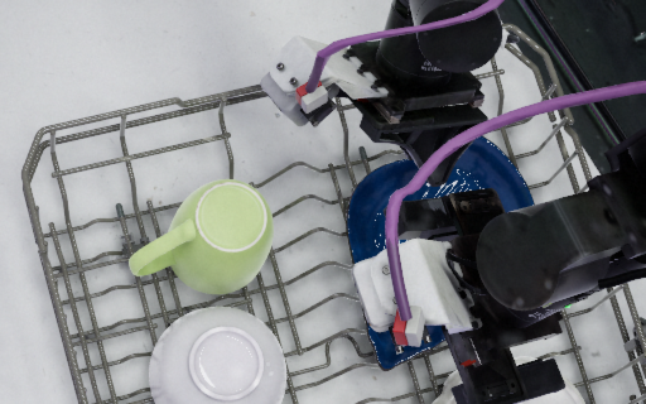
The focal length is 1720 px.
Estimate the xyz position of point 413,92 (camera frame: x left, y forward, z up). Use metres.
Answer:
(-0.064, 1.233, 0.078)

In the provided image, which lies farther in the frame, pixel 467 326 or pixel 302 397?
pixel 302 397

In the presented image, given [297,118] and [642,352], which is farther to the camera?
[642,352]

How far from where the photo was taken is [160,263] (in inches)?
54.76

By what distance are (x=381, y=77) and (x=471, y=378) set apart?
27.3 cm

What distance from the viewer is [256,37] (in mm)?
1500

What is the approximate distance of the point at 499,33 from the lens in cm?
114.6

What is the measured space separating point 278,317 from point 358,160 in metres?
0.152

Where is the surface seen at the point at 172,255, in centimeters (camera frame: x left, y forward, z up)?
(12.1, 138.6, -4.3)

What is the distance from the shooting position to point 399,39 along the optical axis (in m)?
1.225

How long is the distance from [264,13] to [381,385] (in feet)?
1.121

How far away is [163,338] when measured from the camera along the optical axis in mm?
1374

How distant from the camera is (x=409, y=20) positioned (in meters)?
1.214

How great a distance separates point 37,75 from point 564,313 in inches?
19.28

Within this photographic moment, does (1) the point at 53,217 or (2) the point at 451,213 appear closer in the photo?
(2) the point at 451,213

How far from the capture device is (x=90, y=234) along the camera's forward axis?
56.26 inches

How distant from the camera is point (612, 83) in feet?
5.038
